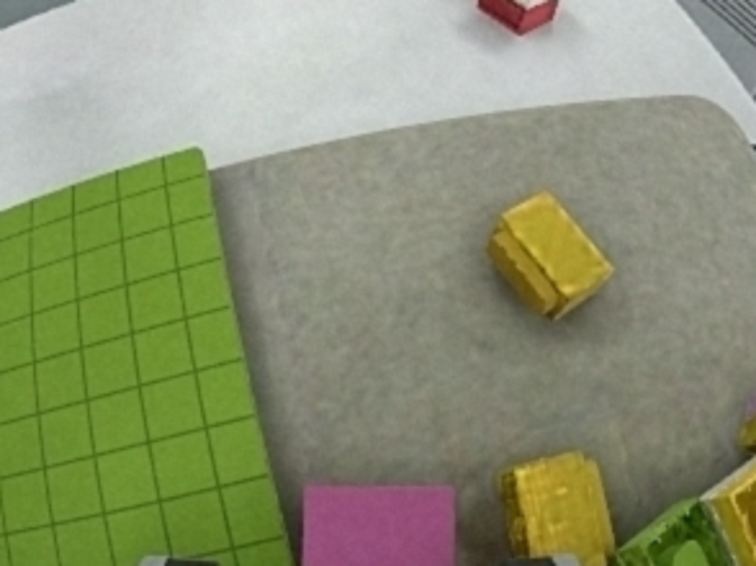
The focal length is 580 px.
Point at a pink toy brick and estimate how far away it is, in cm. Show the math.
Location: (351, 523)
Edge pixels: (303, 539), (454, 542)
Apparent size = √((454 - 303)² + (542 - 539)²) = 151 px
Real size ≈ 3.2 cm
Distance = focal length · real size / apparent size = 580 · 3.2 / 151 = 12.3 cm
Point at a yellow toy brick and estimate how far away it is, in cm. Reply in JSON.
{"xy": [541, 227], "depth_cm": 15.7}
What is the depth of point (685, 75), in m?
0.26
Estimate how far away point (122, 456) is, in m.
0.14
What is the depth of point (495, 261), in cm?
16.6
